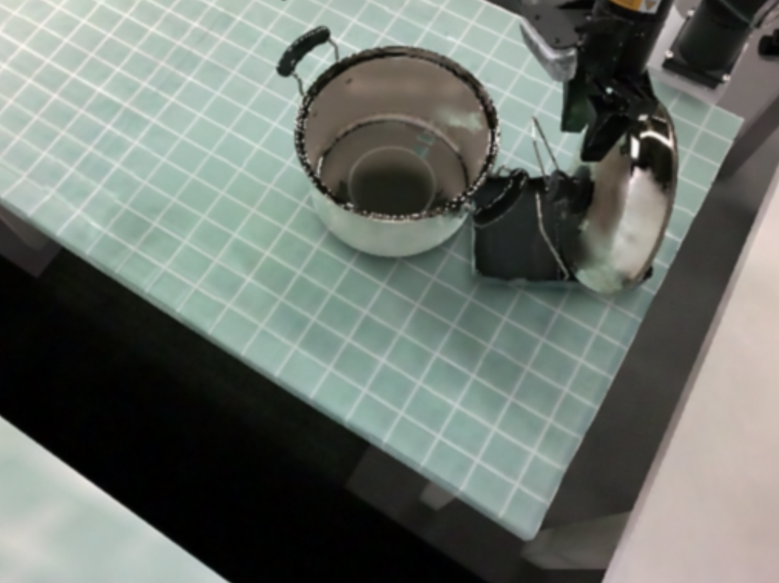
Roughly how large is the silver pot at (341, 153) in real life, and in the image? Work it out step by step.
Physical size ≈ 23.9 cm
Opposite edges: (353, 54), (446, 238)
Apparent size = √((446 − 353)² + (238 − 54)²) = 206 px
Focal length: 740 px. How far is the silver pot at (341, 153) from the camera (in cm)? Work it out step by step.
Depth = focal length × physical size / apparent size = 740 × 23.9 / 206 = 85.9 cm
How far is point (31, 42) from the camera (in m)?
1.037
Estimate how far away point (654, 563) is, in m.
0.756
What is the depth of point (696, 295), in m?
1.639
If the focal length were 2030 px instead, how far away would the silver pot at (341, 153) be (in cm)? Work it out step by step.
Depth = focal length × physical size / apparent size = 2030 × 23.9 / 206 = 235.5 cm
